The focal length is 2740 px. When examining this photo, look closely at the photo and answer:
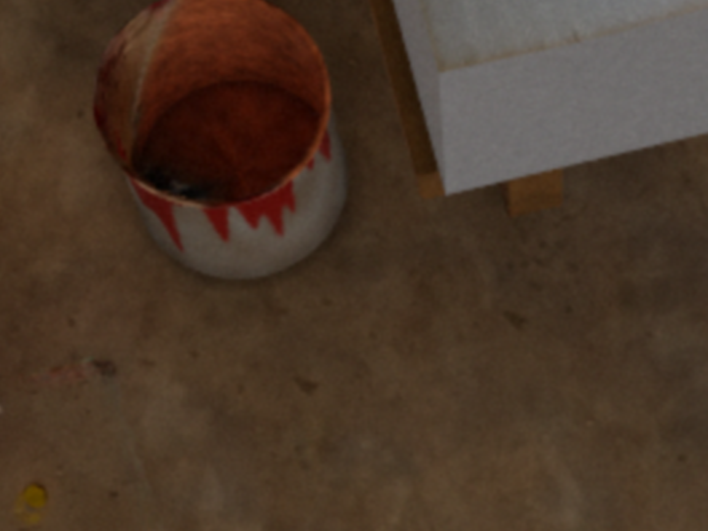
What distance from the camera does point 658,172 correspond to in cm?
161.5

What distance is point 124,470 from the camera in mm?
1590

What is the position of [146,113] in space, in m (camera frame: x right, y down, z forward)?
(-0.124, -0.090, 1.625)

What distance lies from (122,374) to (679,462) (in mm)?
329

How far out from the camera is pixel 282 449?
5.199 feet

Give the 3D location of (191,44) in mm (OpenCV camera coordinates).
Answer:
(-94, -129, 1590)

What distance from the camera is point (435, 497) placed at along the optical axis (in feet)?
5.144

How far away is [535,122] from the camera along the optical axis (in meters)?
1.171

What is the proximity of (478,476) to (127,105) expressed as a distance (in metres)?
0.294

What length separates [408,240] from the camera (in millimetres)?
1617

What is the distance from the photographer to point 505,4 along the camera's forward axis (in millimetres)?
1100

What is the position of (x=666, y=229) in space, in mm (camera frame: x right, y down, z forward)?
(183, -21, 1604)

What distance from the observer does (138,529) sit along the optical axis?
157.8 centimetres

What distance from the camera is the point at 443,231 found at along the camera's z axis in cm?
161.6
